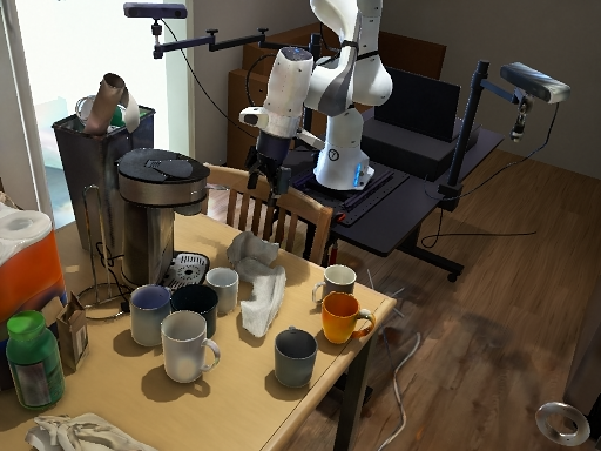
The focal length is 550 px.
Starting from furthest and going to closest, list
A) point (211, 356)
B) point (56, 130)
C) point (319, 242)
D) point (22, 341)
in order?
point (319, 242) → point (56, 130) → point (211, 356) → point (22, 341)

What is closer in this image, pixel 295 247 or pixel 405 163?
pixel 405 163

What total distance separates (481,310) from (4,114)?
2.230 m

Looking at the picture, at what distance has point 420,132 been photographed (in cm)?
213.2

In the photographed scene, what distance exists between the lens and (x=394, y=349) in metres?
2.364

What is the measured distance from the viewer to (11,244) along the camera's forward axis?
990 millimetres

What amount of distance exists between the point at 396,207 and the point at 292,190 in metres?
0.383

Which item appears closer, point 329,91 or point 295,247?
point 329,91

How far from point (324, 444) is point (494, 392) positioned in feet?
2.466

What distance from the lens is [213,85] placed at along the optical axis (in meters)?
3.106

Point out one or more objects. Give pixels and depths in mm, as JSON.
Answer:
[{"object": "green bottle", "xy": [48, 379], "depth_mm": 1018}, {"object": "tall light gray mug", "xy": [176, 336], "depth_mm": 1155}, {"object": "white towel", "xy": [254, 248], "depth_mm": 1468}, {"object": "chair", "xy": [299, 208], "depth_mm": 1635}]

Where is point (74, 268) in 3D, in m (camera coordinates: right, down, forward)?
(-0.579, 0.110, 1.413)

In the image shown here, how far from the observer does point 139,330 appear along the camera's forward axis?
118.3 cm

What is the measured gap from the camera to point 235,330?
1275mm

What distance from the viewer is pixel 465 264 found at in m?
2.948

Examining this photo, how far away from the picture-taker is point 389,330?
2.460 metres

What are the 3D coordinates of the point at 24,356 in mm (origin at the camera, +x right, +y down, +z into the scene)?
(-487, 231, 971)

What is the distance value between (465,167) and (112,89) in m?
1.415
